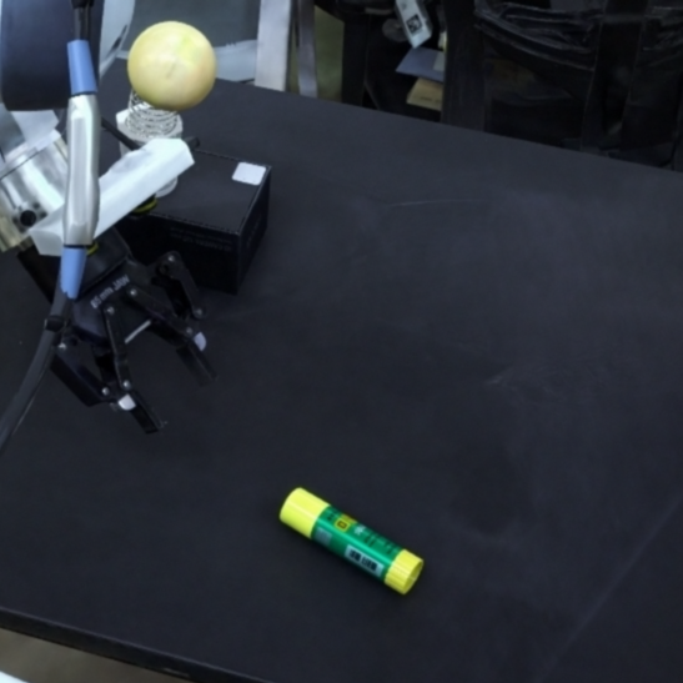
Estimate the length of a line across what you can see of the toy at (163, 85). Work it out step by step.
Actual span ≈ 6.4 cm
Edge pixels: (129, 78), (206, 94)
Span in the image = √((206 - 129)² + (94 - 78)²) = 79 px
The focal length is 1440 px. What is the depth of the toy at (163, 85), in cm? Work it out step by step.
Distance from the camera = focal length · actual span / span in the image = 1440 · 6.4 / 79 = 116.7 cm
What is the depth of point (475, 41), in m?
1.855
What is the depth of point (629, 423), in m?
1.227
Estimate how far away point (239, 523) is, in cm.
114.3
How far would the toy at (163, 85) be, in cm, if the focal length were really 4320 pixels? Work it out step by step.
Distance from the camera = focal length · actual span / span in the image = 4320 · 6.4 / 79 = 350.0 cm
